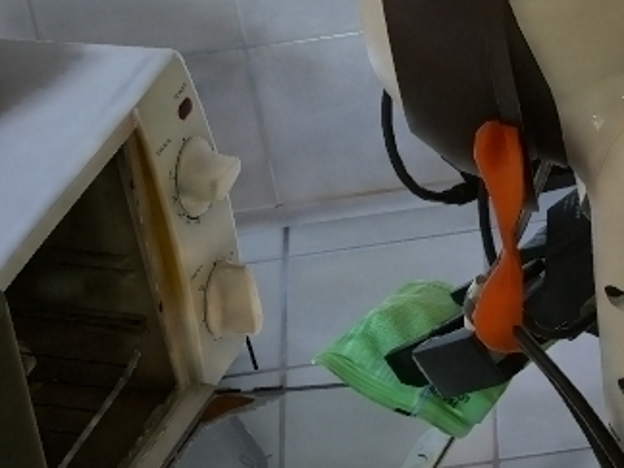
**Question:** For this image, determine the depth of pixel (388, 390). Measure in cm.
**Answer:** 199cm.

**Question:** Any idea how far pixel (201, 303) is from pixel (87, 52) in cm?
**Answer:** 14cm.

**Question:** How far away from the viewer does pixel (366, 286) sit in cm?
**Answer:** 229cm.

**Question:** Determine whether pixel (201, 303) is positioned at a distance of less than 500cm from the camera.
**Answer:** Yep.

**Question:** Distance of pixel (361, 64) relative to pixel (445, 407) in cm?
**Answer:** 37cm.

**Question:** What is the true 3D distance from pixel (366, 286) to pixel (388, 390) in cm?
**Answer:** 30cm.

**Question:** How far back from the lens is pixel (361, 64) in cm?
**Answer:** 231cm.

